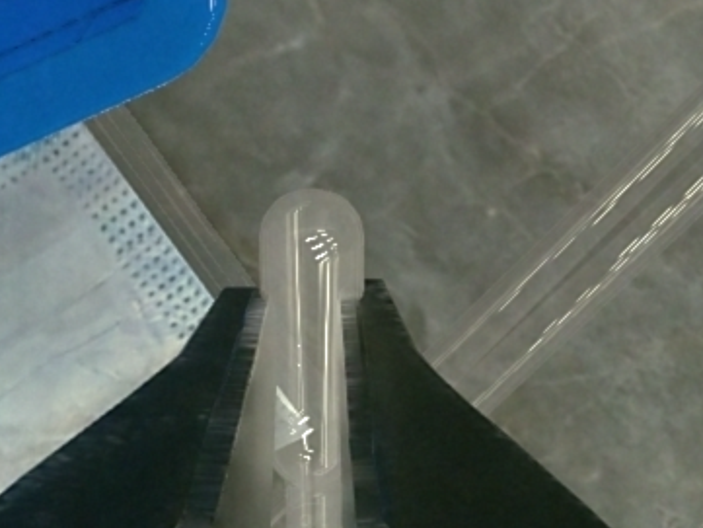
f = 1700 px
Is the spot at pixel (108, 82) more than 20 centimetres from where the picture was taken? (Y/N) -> Y.
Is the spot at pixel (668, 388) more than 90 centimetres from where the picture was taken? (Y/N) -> N.
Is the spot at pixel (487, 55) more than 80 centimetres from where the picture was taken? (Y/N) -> N.
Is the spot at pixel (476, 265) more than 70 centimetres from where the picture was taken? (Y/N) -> N.
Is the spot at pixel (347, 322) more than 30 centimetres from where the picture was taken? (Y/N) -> N.
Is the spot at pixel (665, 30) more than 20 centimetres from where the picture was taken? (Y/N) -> Y.
